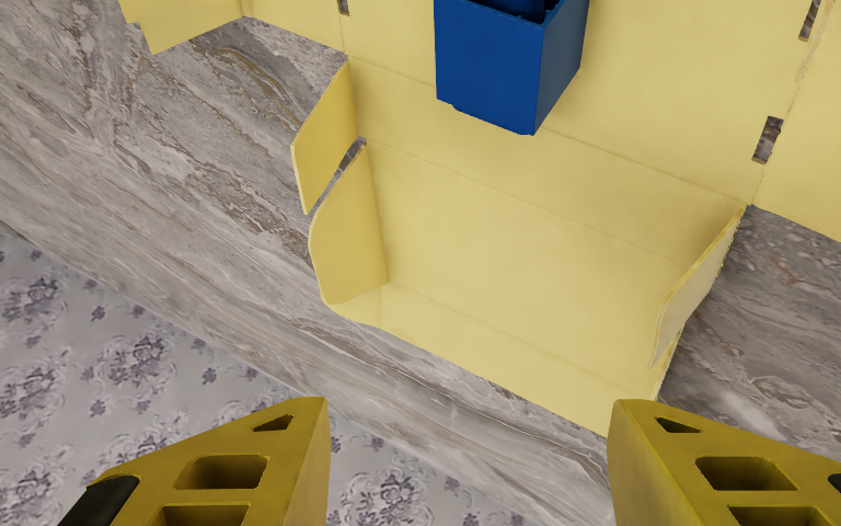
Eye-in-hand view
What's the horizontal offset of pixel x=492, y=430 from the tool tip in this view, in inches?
Close to 1.3 in to the right.
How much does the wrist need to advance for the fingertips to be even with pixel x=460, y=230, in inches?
Pixel x=460, y=230: 7.9 in.
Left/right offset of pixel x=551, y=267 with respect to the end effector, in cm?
4.4 cm to the right to line up with pixel x=551, y=267.
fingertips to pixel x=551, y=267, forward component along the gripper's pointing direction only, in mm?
That'd be 181 mm.
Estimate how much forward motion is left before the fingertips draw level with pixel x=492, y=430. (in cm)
Approximately 25.7 cm.
